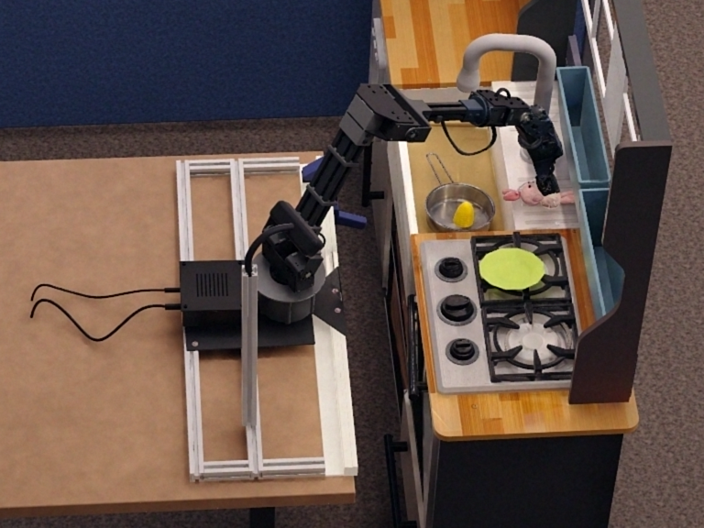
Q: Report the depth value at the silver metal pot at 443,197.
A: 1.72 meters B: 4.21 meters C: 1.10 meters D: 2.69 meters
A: B: 4.21 meters
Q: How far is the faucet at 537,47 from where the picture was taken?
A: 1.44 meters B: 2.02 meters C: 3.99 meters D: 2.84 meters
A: C: 3.99 meters
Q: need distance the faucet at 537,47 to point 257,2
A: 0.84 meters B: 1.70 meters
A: A: 0.84 meters
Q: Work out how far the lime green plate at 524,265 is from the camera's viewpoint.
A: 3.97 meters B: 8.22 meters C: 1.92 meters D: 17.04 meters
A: A: 3.97 meters
